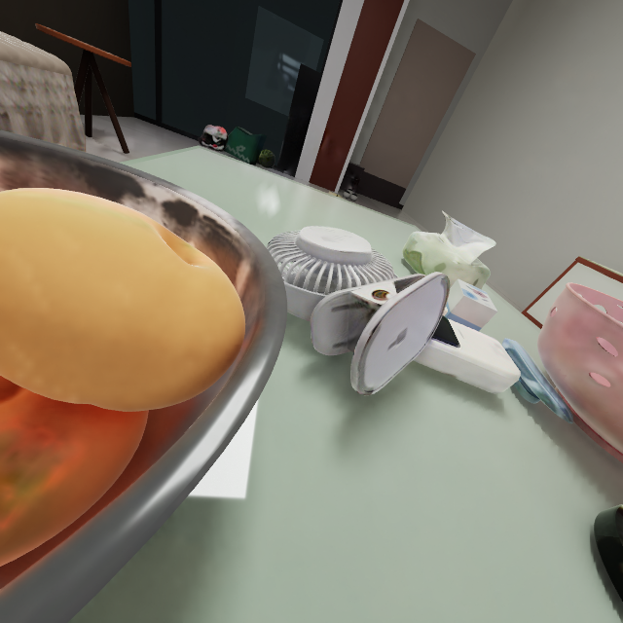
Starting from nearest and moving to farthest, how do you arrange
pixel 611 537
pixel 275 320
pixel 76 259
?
pixel 76 259 < pixel 275 320 < pixel 611 537

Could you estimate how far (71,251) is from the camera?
0.057m

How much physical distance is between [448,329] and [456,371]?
0.138 ft

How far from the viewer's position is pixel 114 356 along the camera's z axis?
0.059 metres

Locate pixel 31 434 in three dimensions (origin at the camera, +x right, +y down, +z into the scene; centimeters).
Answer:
(-7.8, 3.4, 6.9)

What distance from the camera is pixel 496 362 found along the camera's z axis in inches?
9.36

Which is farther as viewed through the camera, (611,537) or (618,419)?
(618,419)

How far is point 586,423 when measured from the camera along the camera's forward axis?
0.261m

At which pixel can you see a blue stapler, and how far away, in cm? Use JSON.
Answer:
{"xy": [531, 391], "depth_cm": 26.8}

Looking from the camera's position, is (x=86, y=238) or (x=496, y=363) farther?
(x=496, y=363)

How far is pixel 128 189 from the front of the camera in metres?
0.183

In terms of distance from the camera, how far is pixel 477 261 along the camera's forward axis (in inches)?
17.34

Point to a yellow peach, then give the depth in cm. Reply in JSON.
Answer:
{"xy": [143, 313], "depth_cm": 6.1}

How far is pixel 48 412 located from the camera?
7.4 cm

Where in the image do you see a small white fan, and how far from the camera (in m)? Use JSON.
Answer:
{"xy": [338, 297], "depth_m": 0.184}

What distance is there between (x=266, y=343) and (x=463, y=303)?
1.005ft

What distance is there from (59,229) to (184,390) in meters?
0.051

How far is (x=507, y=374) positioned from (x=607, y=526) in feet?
0.359

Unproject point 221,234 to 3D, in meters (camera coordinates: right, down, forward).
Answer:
(-0.062, -0.053, 0.171)

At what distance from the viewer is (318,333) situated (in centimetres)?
19.9
